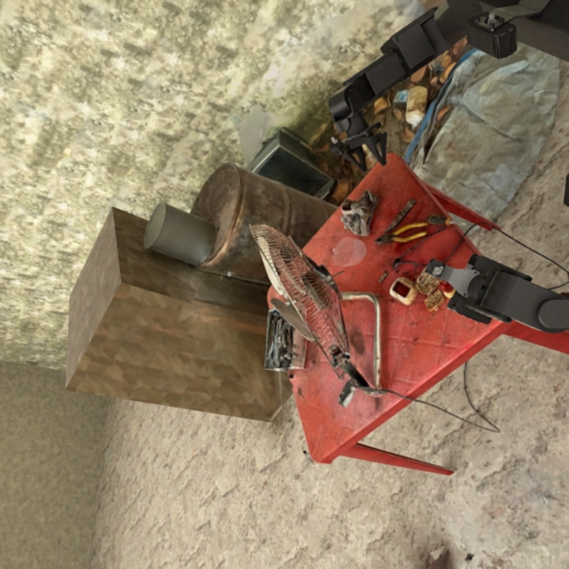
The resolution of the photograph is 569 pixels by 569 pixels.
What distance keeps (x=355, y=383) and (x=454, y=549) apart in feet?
3.082

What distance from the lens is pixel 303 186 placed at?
268.3cm

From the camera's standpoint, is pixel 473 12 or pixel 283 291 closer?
pixel 473 12

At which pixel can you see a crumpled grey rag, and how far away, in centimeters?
[364, 210], 137.5 centimeters

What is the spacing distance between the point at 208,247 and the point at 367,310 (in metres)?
0.983

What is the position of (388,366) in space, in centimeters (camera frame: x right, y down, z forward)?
(26.8, 21.1, 116.1)

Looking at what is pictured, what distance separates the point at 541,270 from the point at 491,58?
1033 millimetres

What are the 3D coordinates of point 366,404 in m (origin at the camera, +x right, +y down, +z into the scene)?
(0.215, 0.314, 1.183)

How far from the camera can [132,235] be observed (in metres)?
2.134

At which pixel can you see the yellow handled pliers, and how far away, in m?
(381, 241), 1.305 m

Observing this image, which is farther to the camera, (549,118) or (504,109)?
(504,109)

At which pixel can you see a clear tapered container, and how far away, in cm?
(341,256), 139.4 cm

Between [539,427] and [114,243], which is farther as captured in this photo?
[114,243]

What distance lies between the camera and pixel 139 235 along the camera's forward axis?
7.154 feet

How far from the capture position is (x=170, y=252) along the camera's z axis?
6.565 feet

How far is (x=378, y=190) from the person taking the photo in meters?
1.396

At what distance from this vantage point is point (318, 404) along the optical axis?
1.330 meters

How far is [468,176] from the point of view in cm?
191.0

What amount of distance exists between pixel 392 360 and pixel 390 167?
60.2 centimetres

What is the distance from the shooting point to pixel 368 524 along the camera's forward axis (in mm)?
1822
